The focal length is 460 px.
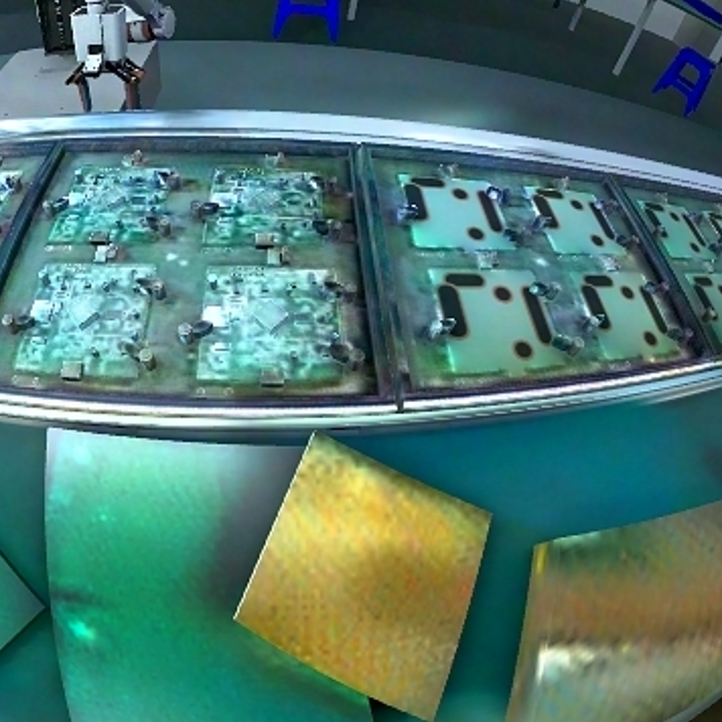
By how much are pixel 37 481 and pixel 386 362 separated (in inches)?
9.71

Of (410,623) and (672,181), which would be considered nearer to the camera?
(410,623)

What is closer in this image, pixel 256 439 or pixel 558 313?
pixel 256 439

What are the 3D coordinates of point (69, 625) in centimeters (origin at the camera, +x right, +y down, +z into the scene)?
(-15.7, 15.1, 19.1)

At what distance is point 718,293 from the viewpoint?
1.381ft

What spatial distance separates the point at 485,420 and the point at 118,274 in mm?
291

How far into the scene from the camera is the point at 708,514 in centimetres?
25.3

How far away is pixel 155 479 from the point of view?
0.240 metres

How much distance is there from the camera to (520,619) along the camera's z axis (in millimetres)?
245

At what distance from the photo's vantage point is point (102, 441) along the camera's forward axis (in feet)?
0.797

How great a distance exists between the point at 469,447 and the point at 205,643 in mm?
201

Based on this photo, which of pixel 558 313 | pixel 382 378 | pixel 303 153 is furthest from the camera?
pixel 303 153

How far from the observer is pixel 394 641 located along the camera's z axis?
0.213 m

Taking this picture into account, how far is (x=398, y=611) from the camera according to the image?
0.222 m

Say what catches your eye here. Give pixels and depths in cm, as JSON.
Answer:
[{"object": "brownish rectangular slab", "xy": [593, 660], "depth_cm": 20.4}, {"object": "circuit board tray", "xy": [256, 266], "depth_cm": 34.4}, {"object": "flat gold panel", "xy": [345, 558], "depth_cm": 22.9}, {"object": "silver conveyor rails", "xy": [78, 128], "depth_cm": 38.0}]

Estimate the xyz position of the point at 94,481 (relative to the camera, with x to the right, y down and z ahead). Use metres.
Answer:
(-0.152, 0.075, 0.231)

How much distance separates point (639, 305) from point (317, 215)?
1.040ft

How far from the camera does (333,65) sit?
74.01 inches
